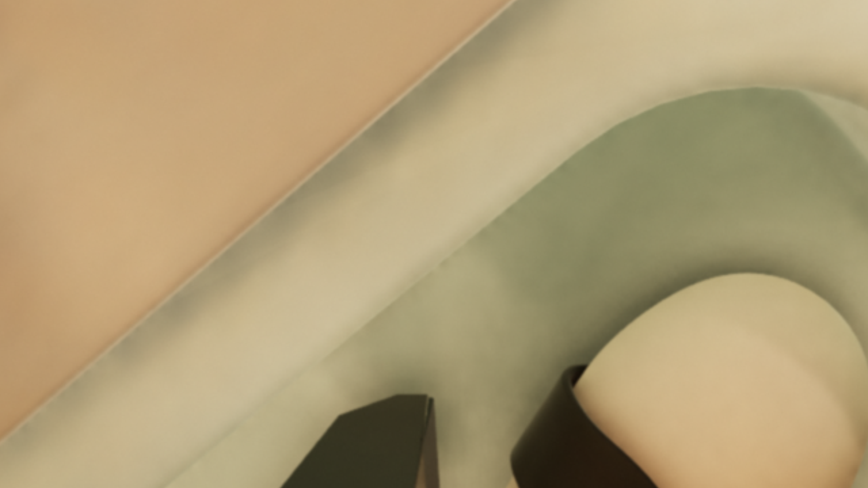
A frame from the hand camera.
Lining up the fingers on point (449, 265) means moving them 28 mm left and 18 mm up.
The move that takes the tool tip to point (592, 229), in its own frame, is 10 mm left, 22 mm up and 20 mm forward.
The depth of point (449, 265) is 199 mm.
